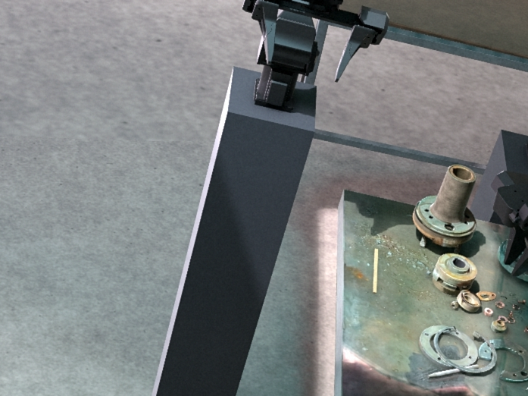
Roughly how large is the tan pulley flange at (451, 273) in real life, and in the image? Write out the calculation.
Physical span ≈ 5.7 cm
Opposite edges: (435, 266), (472, 283)
Span in pixels = √((472 − 435)² + (283 − 266)²) = 41 px
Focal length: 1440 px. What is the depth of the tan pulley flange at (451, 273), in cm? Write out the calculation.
Distance from the camera = focal length × physical span ÷ span in pixels = 1440 × 5.7 ÷ 41 = 200.2 cm
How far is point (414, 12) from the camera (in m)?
3.59
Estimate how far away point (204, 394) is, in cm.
261.5
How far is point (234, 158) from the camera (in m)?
2.29
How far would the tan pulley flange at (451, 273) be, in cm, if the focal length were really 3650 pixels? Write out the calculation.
Distance from the camera = focal length × physical span ÷ span in pixels = 3650 × 5.7 ÷ 41 = 507.4 cm
